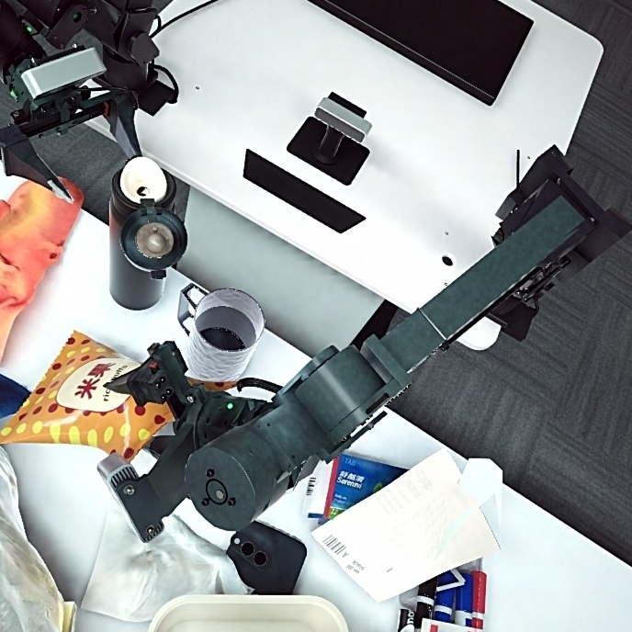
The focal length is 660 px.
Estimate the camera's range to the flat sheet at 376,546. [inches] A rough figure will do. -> 28 in.
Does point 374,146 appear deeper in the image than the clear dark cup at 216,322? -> Yes.
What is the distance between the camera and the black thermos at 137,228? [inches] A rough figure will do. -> 24 in.
